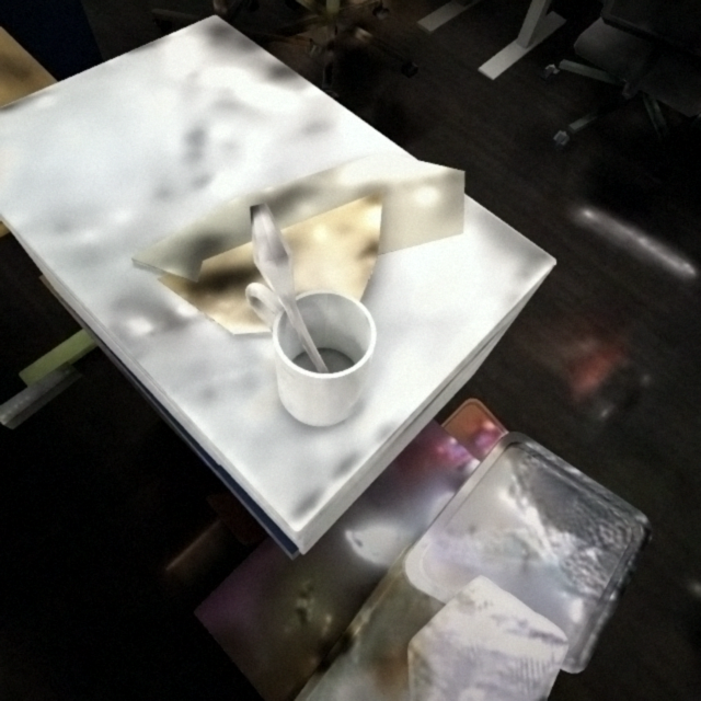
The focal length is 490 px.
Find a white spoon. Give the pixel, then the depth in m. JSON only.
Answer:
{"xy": [278, 255], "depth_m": 0.290}

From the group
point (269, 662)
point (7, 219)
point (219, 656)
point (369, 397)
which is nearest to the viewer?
point (369, 397)

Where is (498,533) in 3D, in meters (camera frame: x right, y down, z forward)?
(0.234, 0.289, 0.776)

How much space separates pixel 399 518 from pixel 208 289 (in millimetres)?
639

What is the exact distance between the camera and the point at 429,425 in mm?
975

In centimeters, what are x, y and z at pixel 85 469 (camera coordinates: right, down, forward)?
(-68.8, 30.9, 128.1)

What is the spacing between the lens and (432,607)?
82.7 cm

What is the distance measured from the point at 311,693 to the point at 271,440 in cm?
62.1

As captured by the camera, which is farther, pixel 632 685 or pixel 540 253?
pixel 632 685

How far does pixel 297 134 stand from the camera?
507 millimetres

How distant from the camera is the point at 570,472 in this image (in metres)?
0.82

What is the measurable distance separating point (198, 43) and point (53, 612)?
4.043 ft

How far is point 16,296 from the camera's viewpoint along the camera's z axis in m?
1.48

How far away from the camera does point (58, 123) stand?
48.2cm

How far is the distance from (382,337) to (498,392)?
1155mm

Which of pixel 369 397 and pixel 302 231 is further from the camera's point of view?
pixel 302 231

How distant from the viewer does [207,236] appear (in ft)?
1.40

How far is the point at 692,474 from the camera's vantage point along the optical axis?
4.634 feet
